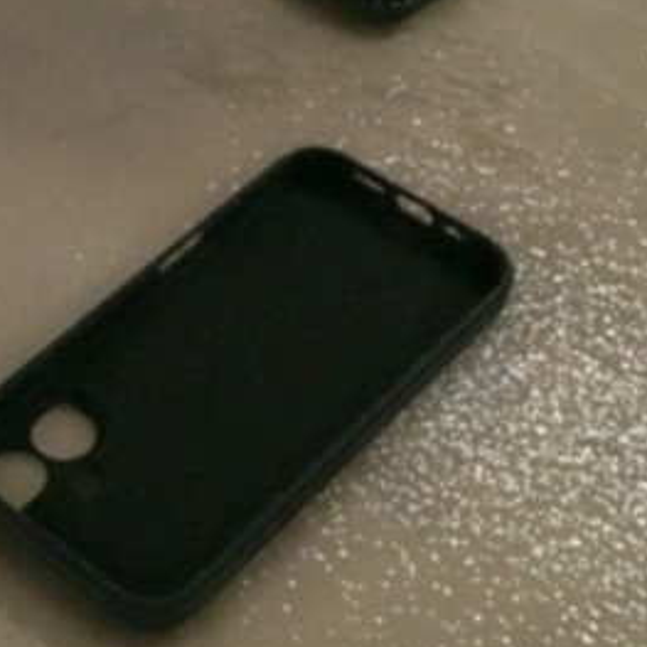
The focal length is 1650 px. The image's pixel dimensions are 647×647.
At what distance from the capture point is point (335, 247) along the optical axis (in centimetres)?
45.7

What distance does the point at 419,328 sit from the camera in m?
0.440

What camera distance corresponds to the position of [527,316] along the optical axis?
0.450 meters

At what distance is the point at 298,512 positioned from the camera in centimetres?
39.5

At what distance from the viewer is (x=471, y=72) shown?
51.5cm

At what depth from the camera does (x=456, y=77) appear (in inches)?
20.20

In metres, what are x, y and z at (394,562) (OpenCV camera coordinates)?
(0.017, 0.057, 0.395)

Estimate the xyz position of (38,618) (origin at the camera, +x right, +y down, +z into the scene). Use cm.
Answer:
(-6.6, 6.8, 37.6)

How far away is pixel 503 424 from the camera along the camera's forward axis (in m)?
0.425

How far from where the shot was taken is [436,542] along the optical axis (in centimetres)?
40.0

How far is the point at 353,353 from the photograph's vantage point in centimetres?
43.3

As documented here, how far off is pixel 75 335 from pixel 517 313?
0.120m

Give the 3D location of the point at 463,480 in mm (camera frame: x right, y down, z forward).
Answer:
(34, 39, 412)
